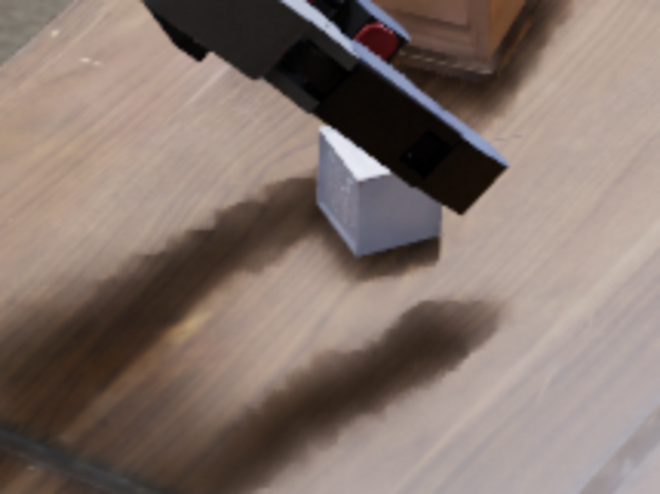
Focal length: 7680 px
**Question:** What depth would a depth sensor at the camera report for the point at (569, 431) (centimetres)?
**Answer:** about 416 centimeters

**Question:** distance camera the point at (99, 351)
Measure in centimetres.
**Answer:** about 421 centimeters

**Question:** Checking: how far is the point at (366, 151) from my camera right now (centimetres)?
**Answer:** about 416 centimeters

